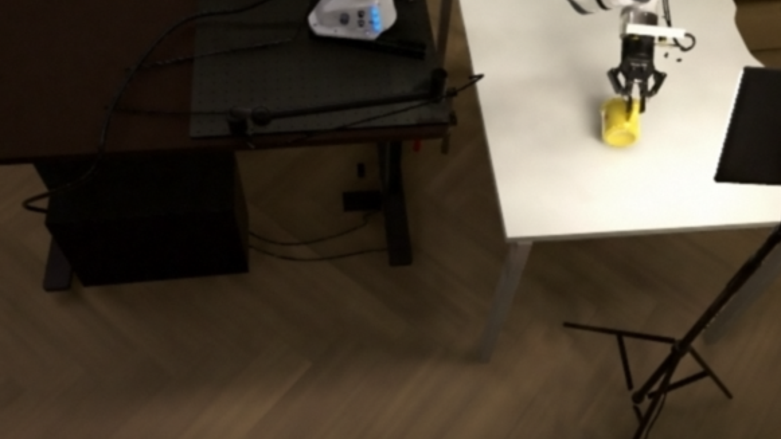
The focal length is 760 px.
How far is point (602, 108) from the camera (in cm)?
185.0
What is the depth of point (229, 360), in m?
2.223
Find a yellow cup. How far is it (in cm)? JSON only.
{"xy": [617, 132], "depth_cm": 179.5}
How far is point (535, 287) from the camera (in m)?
2.431
